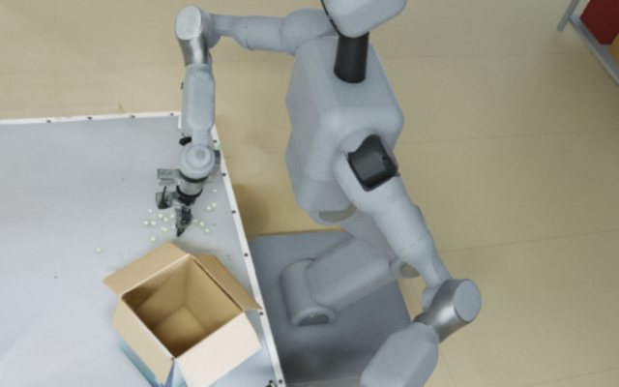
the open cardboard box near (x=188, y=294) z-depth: 6 feet
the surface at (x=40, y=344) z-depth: 6 feet
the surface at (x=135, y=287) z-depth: 5 feet
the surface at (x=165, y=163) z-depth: 7 feet
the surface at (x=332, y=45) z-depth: 5 feet
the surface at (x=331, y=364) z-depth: 7 feet
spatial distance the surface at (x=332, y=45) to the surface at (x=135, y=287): 2 feet
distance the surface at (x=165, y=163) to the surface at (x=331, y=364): 3 feet
